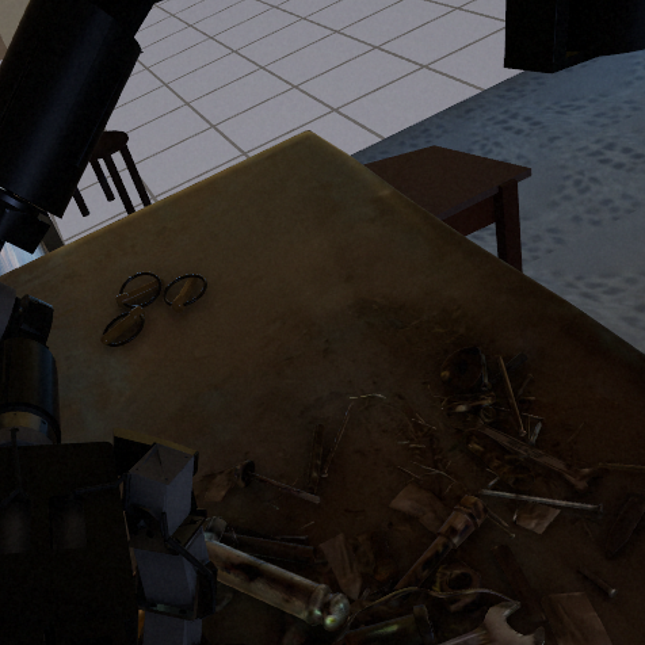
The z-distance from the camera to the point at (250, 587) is 18 inches.
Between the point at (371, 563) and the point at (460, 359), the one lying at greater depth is the point at (460, 359).
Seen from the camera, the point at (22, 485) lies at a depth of 14 inches.
